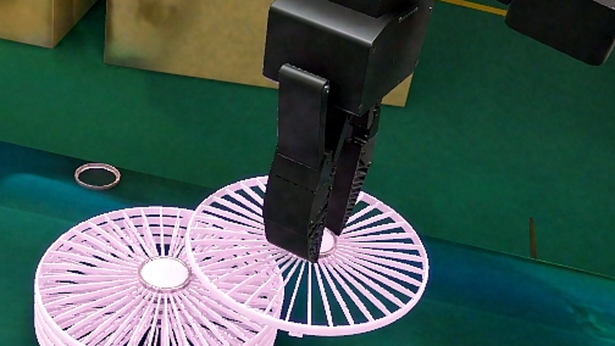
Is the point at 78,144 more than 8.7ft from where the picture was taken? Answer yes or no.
No.
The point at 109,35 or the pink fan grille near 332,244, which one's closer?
The pink fan grille near 332,244.
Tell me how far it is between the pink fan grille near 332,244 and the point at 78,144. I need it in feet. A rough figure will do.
About 5ft.
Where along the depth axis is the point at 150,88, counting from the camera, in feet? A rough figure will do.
About 8ft.
